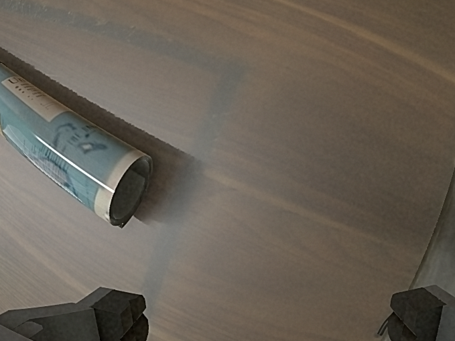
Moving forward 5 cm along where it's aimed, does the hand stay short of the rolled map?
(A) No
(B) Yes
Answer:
B
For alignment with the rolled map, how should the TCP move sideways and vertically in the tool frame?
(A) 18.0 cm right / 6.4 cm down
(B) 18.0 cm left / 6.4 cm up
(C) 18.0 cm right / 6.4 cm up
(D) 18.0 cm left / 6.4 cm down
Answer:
B
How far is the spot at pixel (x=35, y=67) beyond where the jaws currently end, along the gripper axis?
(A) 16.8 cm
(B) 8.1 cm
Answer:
A
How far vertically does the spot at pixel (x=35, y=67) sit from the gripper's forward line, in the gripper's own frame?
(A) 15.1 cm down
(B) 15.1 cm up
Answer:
B
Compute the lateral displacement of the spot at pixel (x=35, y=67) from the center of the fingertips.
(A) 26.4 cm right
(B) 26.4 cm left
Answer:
B
